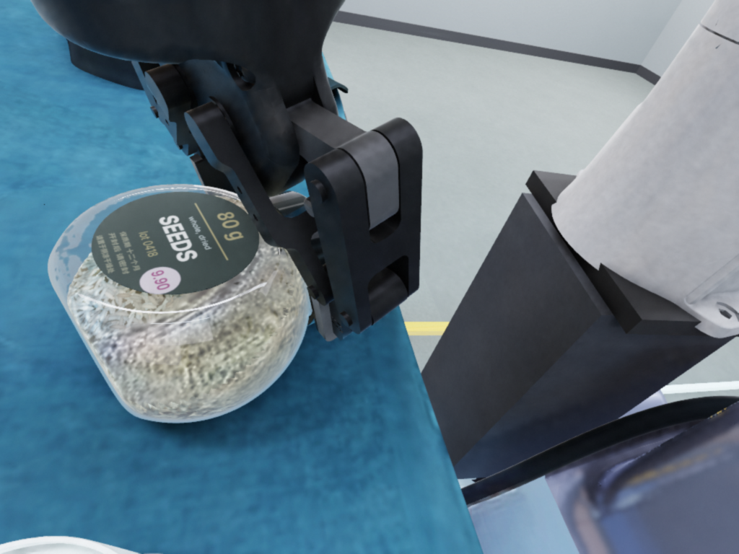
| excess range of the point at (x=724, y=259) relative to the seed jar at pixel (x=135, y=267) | 11.3cm |
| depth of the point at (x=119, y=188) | 25.5cm |
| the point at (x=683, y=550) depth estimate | 24.5cm |
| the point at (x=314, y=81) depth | 9.5cm |
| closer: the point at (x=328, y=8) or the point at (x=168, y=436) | The point at (x=328, y=8) |
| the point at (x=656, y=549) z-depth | 26.1cm |
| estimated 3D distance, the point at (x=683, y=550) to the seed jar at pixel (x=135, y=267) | 33.6cm |
